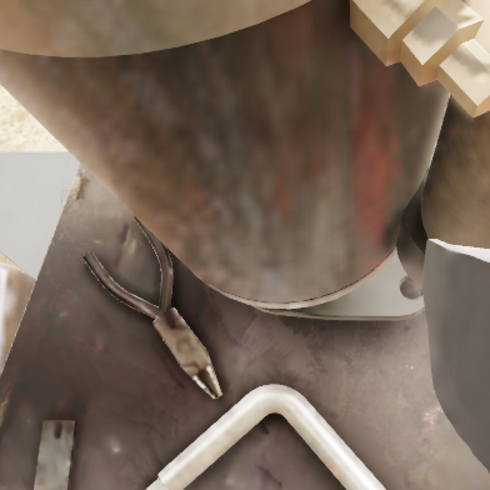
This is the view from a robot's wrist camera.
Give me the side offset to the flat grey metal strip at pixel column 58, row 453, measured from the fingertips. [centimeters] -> 7.5 centimeters to the left, roughly.
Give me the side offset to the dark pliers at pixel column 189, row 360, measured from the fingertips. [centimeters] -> 1.0 centimeters to the right, roughly.
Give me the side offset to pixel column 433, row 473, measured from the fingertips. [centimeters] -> 15.1 centimeters to the right, roughly.
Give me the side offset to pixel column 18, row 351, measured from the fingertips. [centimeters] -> 10.8 centimeters to the left, roughly.
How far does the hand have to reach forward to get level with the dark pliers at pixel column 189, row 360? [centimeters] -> Estimated 31.4 centimeters.
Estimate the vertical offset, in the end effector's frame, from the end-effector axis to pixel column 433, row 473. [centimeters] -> The up/down move of the end effector in its own frame that lines it up with pixel column 433, row 473 is 23.1 centimeters down.
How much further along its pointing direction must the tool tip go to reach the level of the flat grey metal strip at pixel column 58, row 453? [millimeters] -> The flat grey metal strip at pixel column 58, row 453 is 302 millimeters ahead.
